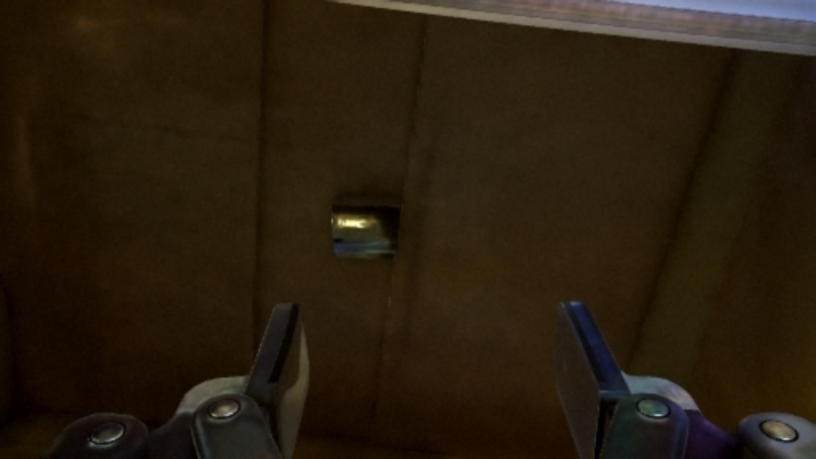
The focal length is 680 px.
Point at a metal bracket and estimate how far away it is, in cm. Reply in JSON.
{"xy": [356, 220], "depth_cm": 43.4}
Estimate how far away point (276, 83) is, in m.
0.42
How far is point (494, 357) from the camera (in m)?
0.50
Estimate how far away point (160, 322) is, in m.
0.48
